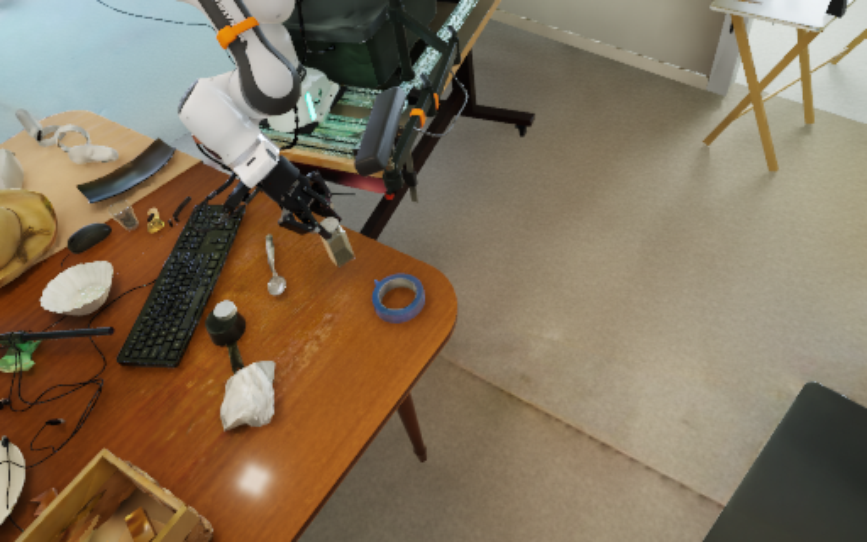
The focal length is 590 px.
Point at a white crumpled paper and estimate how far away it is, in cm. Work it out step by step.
Location: (256, 378)
Edges: (247, 365), (247, 425)
Apparent size = 425 - 365 = 60 px
Real size: about 10.9 cm
Distance from the camera = focal length * real size / apparent size = 590 * 10.9 / 60 = 107.2 cm
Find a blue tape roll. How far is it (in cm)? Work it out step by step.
Location: (388, 314)
Edges: (372, 304), (423, 292)
Apparent size = sqrt((423 - 372)^2 + (304 - 292)^2) = 52 px
Real size: about 10.5 cm
Distance from the camera = focal length * real size / apparent size = 590 * 10.5 / 52 = 119.1 cm
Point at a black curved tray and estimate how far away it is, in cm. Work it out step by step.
Location: (149, 156)
Edges: (86, 197), (171, 147)
Apparent size = sqrt((171 - 86)^2 + (197 - 147)^2) = 99 px
Real size: about 25.5 cm
Distance from the camera = focal length * real size / apparent size = 590 * 25.5 / 99 = 152.0 cm
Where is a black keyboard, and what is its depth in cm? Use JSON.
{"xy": [166, 341], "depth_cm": 120.4}
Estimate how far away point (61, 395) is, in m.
1.164
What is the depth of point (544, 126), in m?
2.742
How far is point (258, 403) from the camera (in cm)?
105.8
